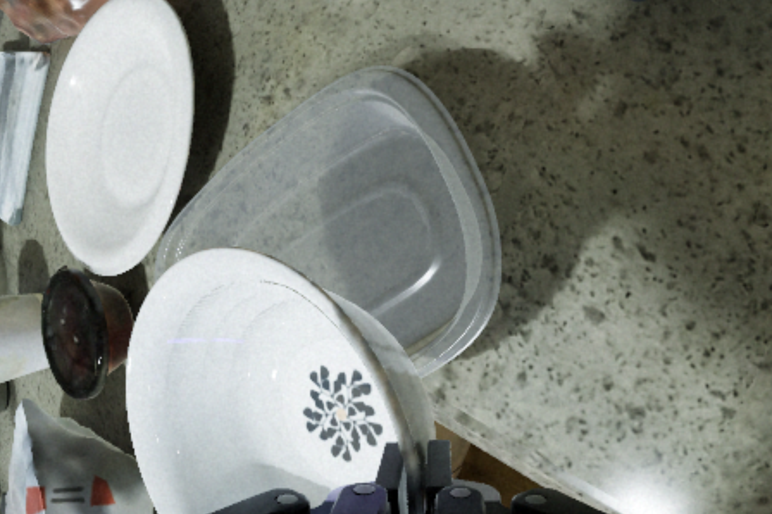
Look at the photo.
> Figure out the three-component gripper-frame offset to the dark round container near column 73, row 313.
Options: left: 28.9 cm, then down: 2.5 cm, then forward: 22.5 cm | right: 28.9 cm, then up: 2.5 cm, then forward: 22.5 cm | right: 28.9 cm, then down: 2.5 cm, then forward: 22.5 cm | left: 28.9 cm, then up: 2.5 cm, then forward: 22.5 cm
left: 28.9 cm, then up: 2.5 cm, then forward: 22.5 cm
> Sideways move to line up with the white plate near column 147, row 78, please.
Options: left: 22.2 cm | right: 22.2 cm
left: 22.2 cm
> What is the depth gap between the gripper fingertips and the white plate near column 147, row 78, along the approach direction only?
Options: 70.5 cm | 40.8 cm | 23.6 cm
23.6 cm
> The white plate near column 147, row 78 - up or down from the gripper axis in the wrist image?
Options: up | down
up
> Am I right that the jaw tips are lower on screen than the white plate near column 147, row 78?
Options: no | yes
yes
